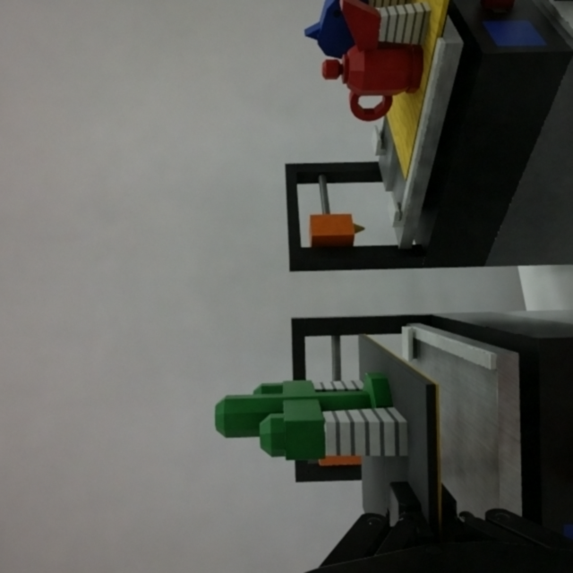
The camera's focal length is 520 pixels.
<question>How far should the end effector advance along its axis to be level with the plate at <403, 106>, in mm? Digits only.</question>
<answer>189</answer>
<question>How far should the end effector advance along its axis to be level with the teapot at <376, 73>, in mm? Digits only.</question>
<answer>138</answer>
